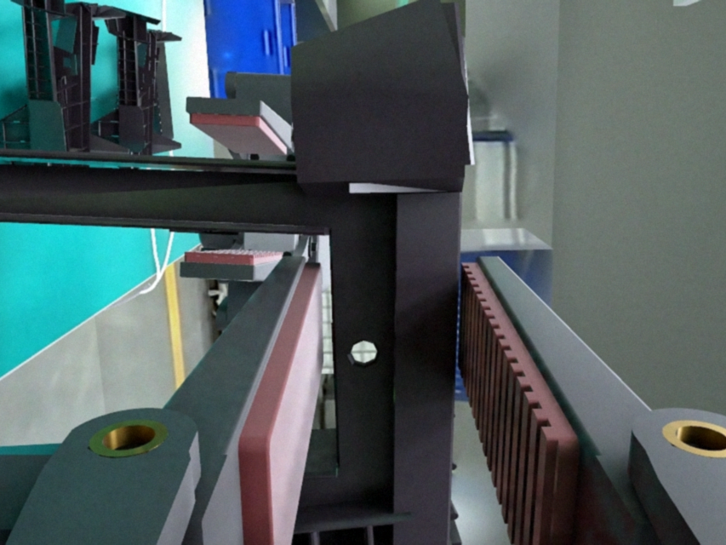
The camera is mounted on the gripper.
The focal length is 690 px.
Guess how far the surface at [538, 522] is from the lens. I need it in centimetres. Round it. The estimated depth of the surface at [538, 522] from the camera is 7 cm.
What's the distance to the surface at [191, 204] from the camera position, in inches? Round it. The surface at [191, 204] is at a depth of 5 in.
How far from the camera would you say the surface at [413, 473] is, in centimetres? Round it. Along the camera's viewing axis, the surface at [413, 473] is 13 cm out.
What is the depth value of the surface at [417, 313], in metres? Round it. The surface at [417, 313] appears at a camera distance of 0.12 m.
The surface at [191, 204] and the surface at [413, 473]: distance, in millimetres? distance from the surface at [191, 204] to the surface at [413, 473] is roughly 64 mm
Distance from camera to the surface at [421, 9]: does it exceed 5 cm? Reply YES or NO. YES
